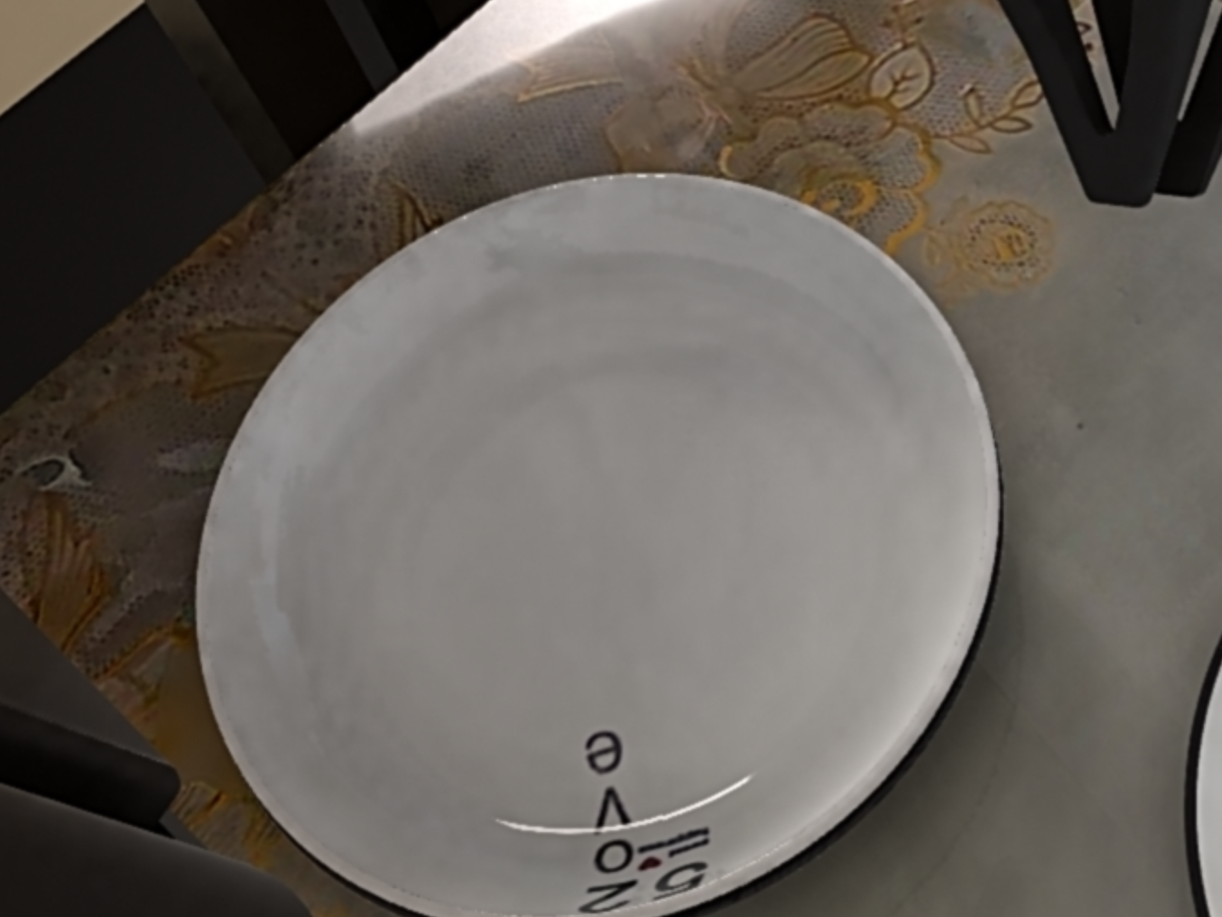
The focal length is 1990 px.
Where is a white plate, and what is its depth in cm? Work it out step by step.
Pixel: (500, 549)
Endpoints: (303, 846), (891, 258)
Apparent size = sqrt((891 - 303)^2 + (846 - 258)^2) = 832 px
True size: about 18.1 cm
Depth = focal length * true size / apparent size = 1990 * 18.1 / 832 = 43.3 cm
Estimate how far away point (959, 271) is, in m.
0.517
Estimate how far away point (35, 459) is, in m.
0.516
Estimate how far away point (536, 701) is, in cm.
44.6
